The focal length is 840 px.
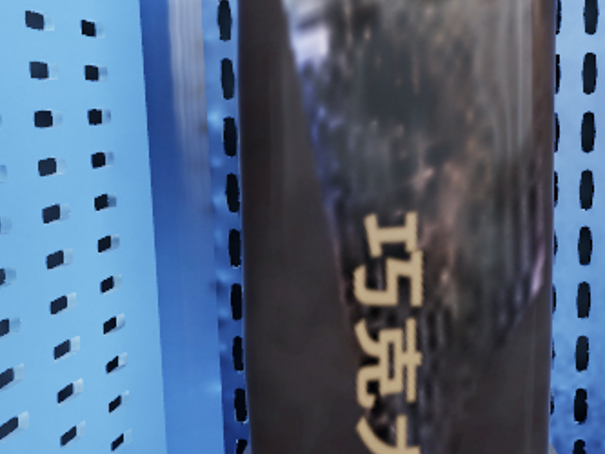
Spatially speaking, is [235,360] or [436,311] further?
[235,360]

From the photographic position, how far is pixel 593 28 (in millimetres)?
172

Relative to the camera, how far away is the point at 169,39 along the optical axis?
6.92 inches

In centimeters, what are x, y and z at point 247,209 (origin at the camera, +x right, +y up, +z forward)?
(-0.8, 0.2, 12.2)

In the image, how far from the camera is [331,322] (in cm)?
12.1

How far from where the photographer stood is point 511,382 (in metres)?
0.119

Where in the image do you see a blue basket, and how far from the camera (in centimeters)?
(157, 11), 17.4 centimeters

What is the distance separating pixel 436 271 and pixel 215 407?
0.283ft

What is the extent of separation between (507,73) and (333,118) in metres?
0.025

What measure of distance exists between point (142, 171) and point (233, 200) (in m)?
0.022

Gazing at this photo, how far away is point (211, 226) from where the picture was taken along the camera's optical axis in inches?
7.18

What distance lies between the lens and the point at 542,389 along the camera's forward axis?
0.121 metres

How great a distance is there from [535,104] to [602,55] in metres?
0.062

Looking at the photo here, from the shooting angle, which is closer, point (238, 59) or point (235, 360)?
point (238, 59)

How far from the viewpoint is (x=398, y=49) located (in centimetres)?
11.6

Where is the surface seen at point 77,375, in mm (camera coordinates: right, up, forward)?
(-39, -26, 150)

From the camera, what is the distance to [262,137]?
0.392 feet

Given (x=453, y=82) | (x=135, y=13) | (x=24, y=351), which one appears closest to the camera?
(x=453, y=82)
